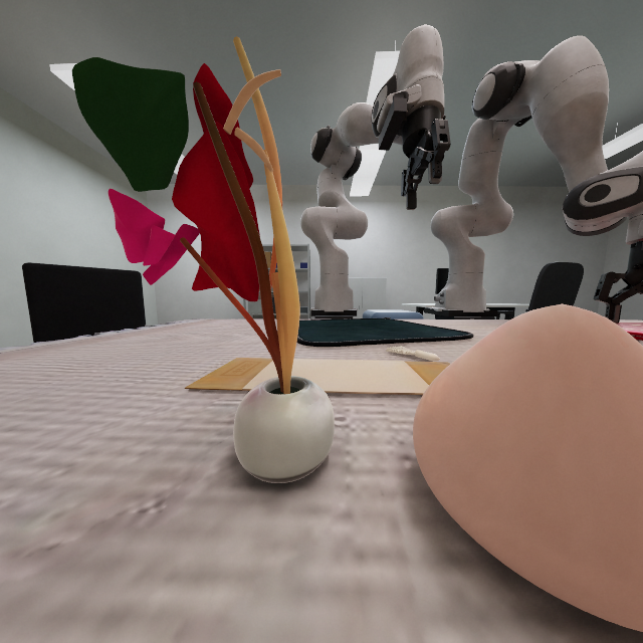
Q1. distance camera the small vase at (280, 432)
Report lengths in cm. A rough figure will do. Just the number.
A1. 7

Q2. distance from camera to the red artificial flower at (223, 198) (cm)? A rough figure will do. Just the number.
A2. 7

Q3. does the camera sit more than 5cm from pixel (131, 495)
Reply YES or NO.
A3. YES

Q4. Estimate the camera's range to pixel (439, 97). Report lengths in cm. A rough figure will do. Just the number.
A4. 41

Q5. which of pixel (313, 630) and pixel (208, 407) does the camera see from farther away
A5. pixel (208, 407)

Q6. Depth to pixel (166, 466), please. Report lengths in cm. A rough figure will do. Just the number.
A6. 8

